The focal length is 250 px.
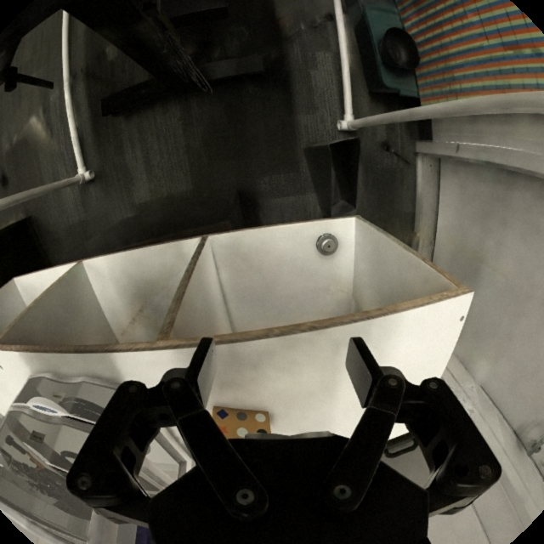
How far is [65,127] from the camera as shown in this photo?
69.0 cm

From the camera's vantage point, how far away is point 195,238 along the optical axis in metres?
0.45

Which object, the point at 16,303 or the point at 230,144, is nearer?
the point at 16,303

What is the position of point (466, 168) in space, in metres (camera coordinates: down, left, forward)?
(-0.424, -0.797, 0.742)

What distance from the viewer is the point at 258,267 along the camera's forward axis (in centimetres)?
49.4

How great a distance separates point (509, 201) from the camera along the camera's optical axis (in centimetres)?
56.2

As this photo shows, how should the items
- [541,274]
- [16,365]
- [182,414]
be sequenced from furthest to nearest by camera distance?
1. [541,274]
2. [16,365]
3. [182,414]

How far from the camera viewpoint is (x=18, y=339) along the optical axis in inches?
8.95

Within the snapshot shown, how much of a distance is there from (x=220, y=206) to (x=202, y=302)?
0.37 metres

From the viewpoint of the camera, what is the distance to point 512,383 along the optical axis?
22.22 inches

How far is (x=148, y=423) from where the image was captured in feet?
0.28

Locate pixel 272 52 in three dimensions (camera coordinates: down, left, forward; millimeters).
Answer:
(-843, -2, 695)

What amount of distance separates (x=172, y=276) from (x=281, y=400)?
352mm

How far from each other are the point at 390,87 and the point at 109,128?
1077 mm

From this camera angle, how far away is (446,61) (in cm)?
43.1

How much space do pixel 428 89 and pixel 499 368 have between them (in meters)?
1.08

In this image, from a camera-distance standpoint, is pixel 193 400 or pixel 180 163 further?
pixel 180 163
